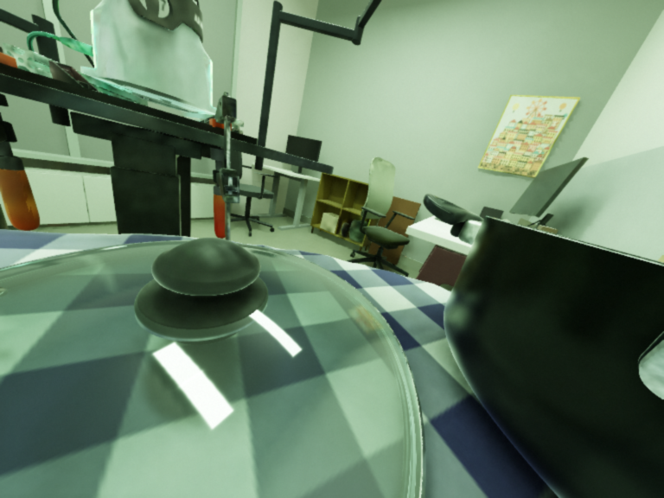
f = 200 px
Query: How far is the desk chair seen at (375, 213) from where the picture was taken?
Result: Approx. 1755 mm
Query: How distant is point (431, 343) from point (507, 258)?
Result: Approx. 94 mm
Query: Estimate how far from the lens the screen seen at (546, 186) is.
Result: Approx. 1313 mm
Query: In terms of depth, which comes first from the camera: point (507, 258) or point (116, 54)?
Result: Point (507, 258)
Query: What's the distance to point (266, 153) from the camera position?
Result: Approx. 314 mm
